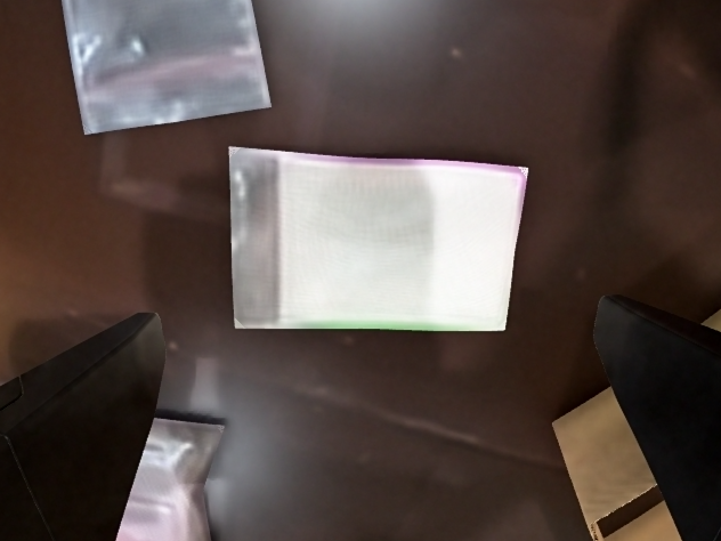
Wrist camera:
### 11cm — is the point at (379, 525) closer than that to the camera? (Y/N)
N.

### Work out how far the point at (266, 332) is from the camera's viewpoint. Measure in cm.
Around 15.3cm.

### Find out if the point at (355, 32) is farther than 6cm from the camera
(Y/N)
Y.

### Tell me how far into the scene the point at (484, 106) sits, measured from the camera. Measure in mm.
Around 138mm.

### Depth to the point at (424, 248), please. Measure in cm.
Around 13.9cm.

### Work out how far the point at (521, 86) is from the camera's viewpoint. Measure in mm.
Around 137mm.

